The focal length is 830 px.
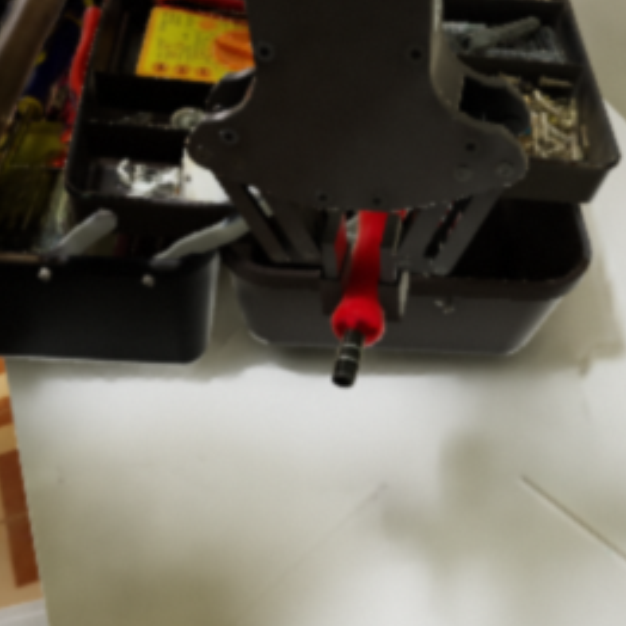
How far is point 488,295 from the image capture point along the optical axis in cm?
41.7

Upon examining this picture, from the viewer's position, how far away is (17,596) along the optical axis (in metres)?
1.191

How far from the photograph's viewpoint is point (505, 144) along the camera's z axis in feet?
0.673

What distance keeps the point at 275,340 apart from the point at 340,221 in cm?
21.8

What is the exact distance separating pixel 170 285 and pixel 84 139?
8.9 centimetres

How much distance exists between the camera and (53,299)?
42.8cm

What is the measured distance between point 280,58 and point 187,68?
0.911 ft

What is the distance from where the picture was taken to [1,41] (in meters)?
0.486

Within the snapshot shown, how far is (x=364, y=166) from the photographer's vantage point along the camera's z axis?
21.9 cm

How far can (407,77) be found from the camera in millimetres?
197

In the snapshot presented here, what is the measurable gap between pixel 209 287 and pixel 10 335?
118 millimetres

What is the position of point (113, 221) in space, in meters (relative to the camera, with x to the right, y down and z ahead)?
(-0.095, -0.043, 0.388)

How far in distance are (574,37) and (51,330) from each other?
32.0 centimetres

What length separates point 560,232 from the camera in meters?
0.463

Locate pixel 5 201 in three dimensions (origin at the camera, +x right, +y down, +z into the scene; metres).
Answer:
(-0.185, -0.067, 0.491)

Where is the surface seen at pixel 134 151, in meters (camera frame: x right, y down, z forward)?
(-0.094, -0.085, 0.434)

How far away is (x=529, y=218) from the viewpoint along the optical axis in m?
0.508
